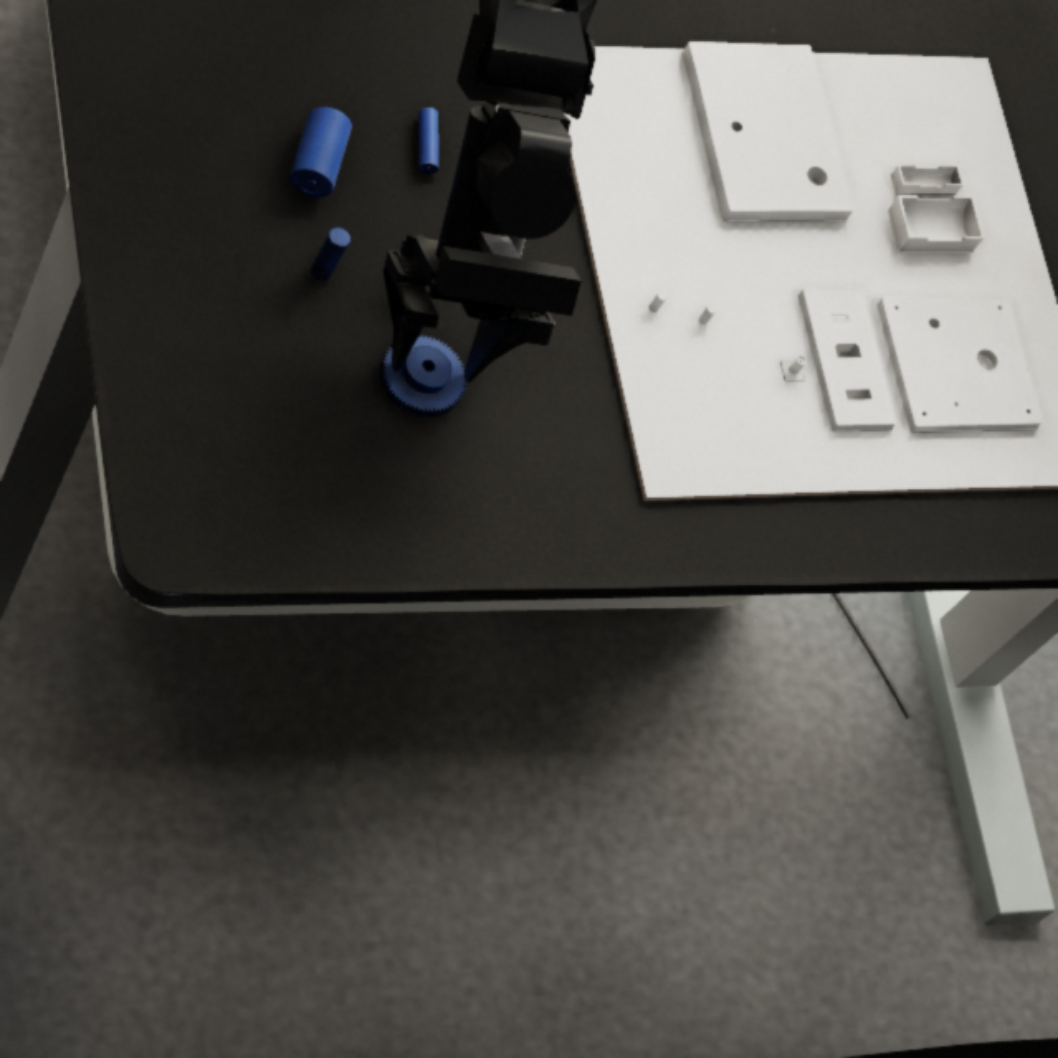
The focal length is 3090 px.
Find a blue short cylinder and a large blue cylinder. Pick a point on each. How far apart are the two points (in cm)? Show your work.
Blue short cylinder: pixel (334, 242), depth ≈ 216.4 cm
Large blue cylinder: pixel (324, 147), depth ≈ 221.5 cm
Offset in the image plane ≈ 7.3 cm
Depth offset = 221.5 − 216.4 = 5.1 cm
Total distance = √(offset in the image plane² + depth offset²) = √(7.3² + 5.1²) = 8.9 cm
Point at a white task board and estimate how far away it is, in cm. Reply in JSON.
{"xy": [807, 248], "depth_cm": 235.3}
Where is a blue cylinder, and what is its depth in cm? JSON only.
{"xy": [424, 142], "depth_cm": 227.0}
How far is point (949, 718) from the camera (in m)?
3.314
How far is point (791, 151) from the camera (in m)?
2.371
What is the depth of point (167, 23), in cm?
225.8
